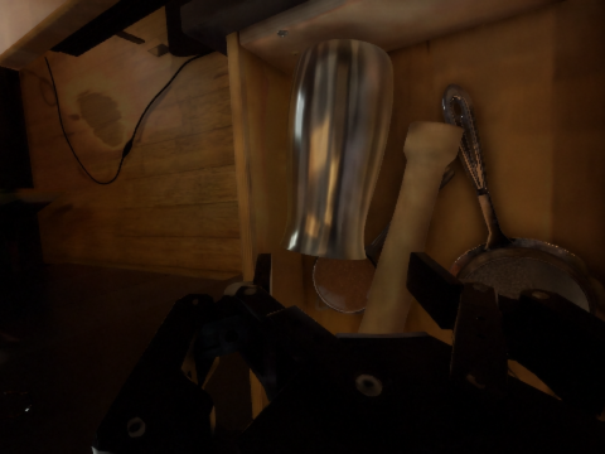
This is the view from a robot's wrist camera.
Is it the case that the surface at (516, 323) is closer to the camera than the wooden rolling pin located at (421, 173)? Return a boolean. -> true
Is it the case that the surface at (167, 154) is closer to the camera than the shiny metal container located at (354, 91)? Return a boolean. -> false
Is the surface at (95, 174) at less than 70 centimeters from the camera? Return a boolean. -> false
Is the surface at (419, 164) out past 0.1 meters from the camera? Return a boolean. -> true
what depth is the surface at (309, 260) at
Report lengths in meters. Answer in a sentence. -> The z-distance from the camera to the surface at (309, 260) is 0.334 meters.
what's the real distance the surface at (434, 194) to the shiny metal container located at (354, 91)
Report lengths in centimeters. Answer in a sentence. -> The estimated distance from the shiny metal container located at (354, 91) to the surface at (434, 194) is 9.9 centimeters.
